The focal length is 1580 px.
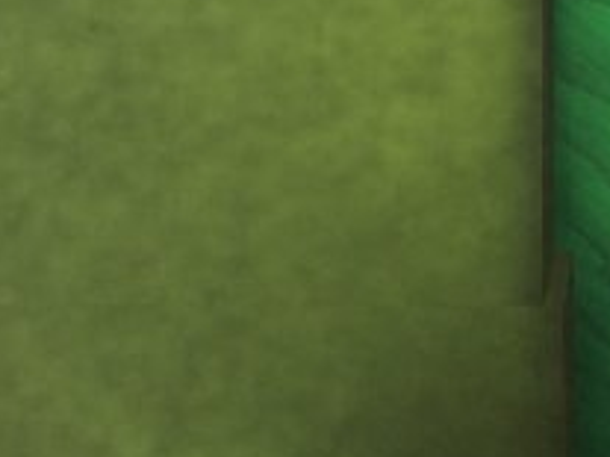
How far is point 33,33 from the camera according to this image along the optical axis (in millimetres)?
151

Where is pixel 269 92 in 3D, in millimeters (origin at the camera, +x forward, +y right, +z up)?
(148, -3, 13)

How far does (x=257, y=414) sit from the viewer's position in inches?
5.62

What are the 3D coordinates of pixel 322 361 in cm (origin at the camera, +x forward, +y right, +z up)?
(14.3, 0.2, -1.2)

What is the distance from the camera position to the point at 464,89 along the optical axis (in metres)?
0.146

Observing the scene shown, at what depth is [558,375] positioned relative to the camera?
0.461ft

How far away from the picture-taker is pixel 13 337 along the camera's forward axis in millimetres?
146

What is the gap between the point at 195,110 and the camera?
148mm

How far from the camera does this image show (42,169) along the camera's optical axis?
149 millimetres

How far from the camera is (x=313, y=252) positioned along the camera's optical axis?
0.145 meters

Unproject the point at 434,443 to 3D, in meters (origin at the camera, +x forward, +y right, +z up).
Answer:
(0.141, 0.012, -0.019)

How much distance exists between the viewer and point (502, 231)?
14.3 centimetres
